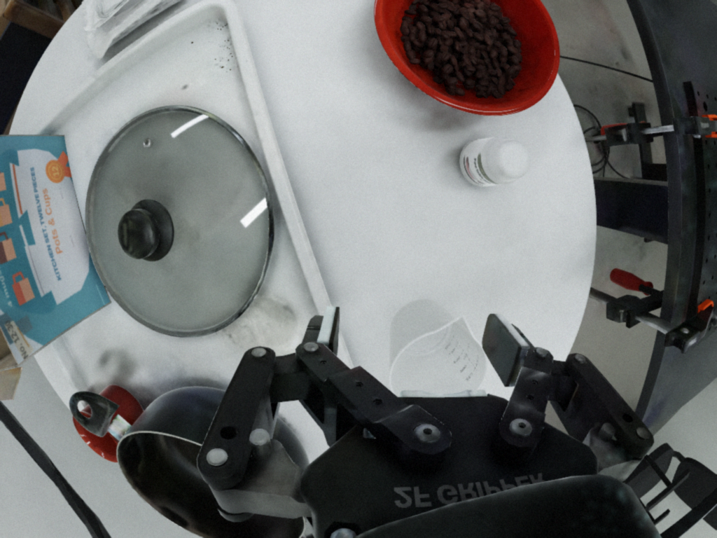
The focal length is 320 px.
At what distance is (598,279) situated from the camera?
109.5cm

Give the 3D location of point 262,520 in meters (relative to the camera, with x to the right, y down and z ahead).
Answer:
(-0.139, 0.365, 0.342)

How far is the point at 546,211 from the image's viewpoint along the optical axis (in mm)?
284

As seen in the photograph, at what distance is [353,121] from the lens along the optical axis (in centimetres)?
26.4

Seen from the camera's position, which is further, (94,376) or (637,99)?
(637,99)

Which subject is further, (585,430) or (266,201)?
(266,201)

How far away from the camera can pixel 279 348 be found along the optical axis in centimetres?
32.0

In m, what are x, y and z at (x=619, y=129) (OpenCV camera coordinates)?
(0.269, -0.144, 0.223)

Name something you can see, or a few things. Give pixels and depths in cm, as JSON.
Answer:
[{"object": "white bottle", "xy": [484, 169], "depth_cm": 22.7}, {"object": "glass pot lid", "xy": [158, 200], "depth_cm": 24.8}]

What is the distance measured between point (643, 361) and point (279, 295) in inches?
79.44

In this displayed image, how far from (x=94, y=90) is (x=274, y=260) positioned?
0.30m

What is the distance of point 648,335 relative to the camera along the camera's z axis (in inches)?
46.63

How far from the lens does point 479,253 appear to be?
0.971 ft

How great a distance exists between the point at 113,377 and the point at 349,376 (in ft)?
1.47

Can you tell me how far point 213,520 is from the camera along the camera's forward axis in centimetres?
32.6

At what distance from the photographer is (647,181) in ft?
1.02

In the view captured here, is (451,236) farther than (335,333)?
Yes

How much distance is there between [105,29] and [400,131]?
0.35m
